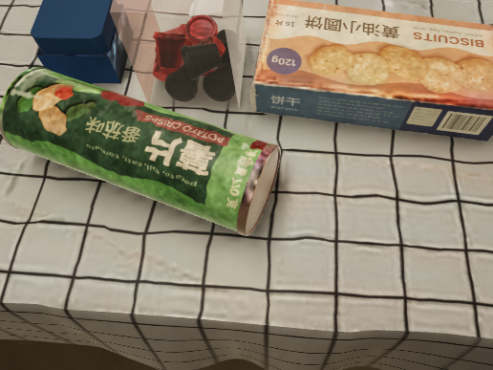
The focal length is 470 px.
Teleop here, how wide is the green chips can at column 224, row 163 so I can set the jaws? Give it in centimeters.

Around 6.3 cm.

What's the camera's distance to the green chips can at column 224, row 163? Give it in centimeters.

Around 30.5 cm.

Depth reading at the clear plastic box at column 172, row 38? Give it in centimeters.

Around 33.6 cm.

